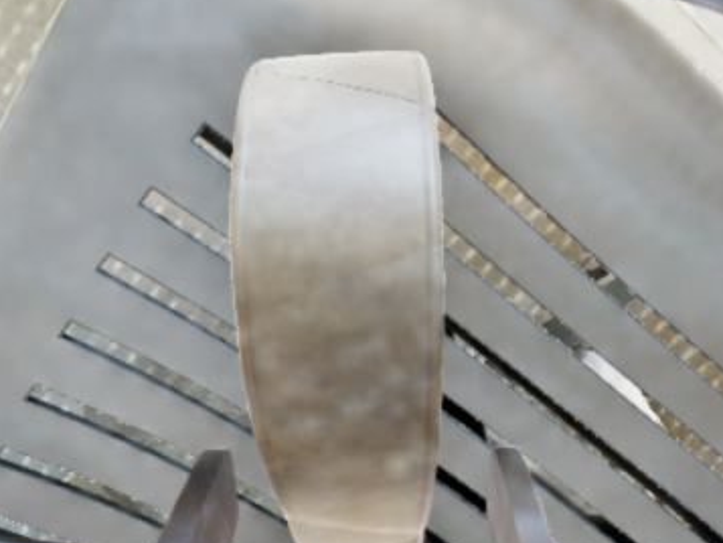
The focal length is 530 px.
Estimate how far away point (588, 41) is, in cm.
17.8
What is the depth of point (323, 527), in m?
0.14
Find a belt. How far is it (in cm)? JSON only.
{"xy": [310, 183], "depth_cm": 9.2}
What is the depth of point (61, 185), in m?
0.16
